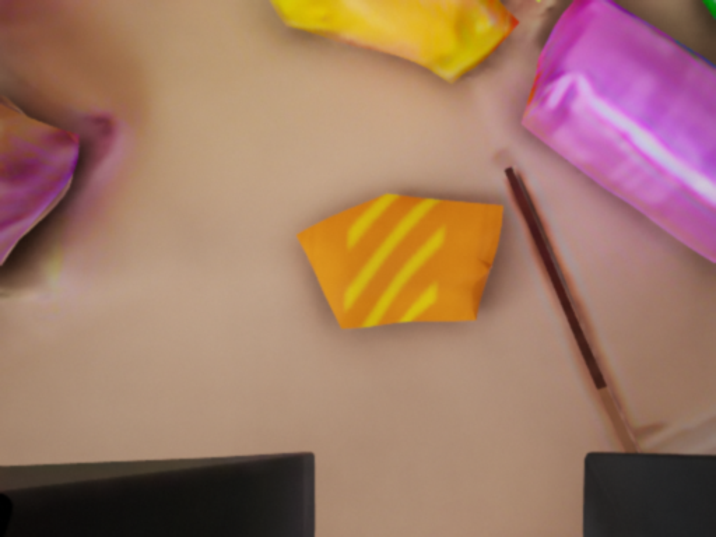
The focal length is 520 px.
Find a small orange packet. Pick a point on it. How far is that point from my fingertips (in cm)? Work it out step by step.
Where the fingertips would meet: at (448, 496), depth ≈ 7.9 cm
Small orange packet: at (362, 285), depth ≈ 12.8 cm
Forward = object depth - fingertip depth = 12.8 - 7.9 = 4.9 cm
Right of the fingertips ≈ -1.3 cm
Down from the fingertips ≈ -3.1 cm
Distance = √(forward² + right² + down²) = √(4.9² + (-1.3)² + (-3.1)²) = 5.9 cm
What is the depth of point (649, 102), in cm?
12.1
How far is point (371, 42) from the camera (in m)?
0.13
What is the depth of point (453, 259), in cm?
13.0
